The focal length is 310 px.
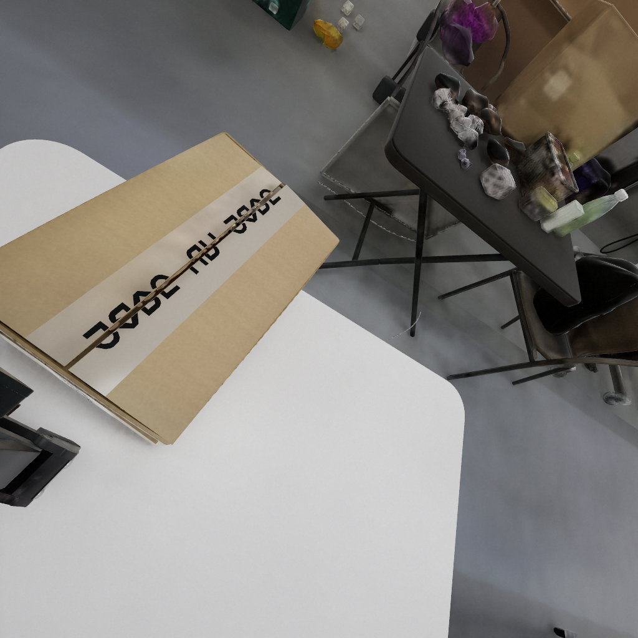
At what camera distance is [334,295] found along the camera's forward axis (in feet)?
4.75

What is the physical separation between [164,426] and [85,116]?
1.53m

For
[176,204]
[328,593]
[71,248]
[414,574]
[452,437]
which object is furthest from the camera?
[452,437]

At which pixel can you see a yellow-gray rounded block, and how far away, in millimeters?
(535, 202), 922 millimeters

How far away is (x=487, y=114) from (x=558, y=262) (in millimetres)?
512

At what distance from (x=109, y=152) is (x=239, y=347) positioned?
54.18 inches

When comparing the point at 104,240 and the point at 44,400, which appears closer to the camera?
the point at 104,240

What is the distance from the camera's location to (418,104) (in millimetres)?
878

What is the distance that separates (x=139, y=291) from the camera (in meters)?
0.19

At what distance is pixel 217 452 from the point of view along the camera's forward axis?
10.88 inches

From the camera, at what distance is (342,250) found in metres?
1.57

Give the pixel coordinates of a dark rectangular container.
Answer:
(535, 168)

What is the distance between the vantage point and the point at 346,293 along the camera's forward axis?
1.49m

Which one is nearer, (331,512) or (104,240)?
(104,240)

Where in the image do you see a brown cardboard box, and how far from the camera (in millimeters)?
(159,257), 205 millimeters

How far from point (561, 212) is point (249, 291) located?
3.630 feet

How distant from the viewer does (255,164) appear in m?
0.27

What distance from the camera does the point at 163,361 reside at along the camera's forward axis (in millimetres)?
186

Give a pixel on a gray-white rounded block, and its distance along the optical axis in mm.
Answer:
(499, 187), 842 mm

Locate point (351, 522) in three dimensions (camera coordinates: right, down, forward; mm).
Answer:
(32, 205, 312)

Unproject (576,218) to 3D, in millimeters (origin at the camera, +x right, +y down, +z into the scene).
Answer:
(800, -313, 961)
